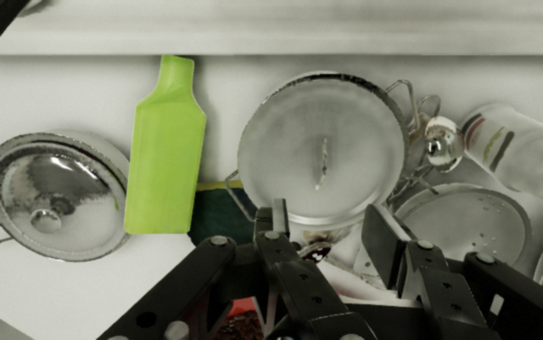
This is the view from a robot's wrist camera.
The steel pot near (312, 76) appears at a camera distance of 184mm.
From the lens, point (156, 261) is about 292mm away.
From where the picture was taken, the shiny silver utensil near (439, 151) is about 215mm away.
Seen from the camera, point (375, 257) lies at a depth of 149mm.
The distance from the camera to point (232, 281) comes out to 113mm.
Measured from the camera, the farther of point (92, 291) and point (393, 10) is point (92, 291).
